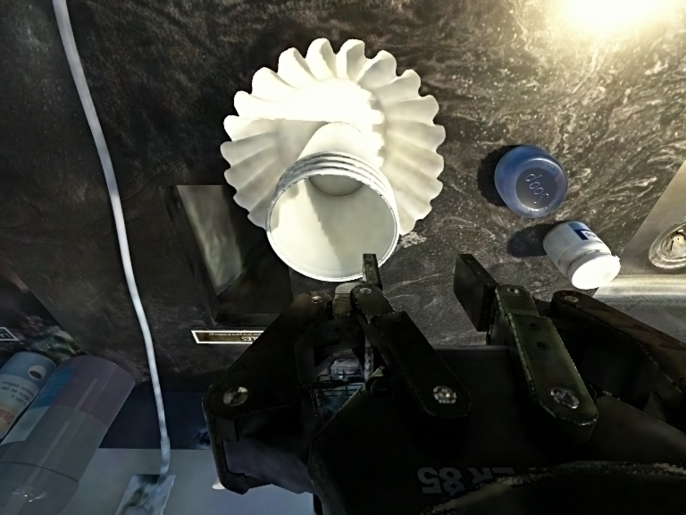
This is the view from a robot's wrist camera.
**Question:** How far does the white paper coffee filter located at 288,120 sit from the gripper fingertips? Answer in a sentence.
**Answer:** Measured at the fingertips, my distance to the white paper coffee filter is 20.5cm.

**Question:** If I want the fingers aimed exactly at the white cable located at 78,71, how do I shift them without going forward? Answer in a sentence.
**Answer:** To point right at the white cable, I need to shift 24.9cm to the left and 10.5cm up.

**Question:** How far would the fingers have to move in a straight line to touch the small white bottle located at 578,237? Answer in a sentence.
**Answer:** From the fingertips, the distance to the small white bottle located at 578,237 comes to 27.2cm.

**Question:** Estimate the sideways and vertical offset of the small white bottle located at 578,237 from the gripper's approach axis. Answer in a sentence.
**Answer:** Aligning the claw with the small white bottle located at 578,237 in the end effector's frame takes 20.6cm to the right and 4.4cm down.

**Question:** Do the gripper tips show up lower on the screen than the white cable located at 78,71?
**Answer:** Yes.

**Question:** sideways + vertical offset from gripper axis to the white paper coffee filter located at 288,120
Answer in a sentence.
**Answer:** Aligning the claw with the white paper coffee filter located at 288,120 in the gripper frame takes 9.1cm to the left and 6.9cm up.

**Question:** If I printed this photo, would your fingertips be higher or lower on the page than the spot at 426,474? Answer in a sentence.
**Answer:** The fingertips are higher in the photo.

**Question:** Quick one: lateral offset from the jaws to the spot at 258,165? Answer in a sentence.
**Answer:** The side offset from the fingertips to the spot at 258,165 works out to 11.7cm to the left.

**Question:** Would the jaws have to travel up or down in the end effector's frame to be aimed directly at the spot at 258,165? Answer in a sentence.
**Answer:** To aim directly at the spot at 258,165, the end effector must shift, in its own frame, up.

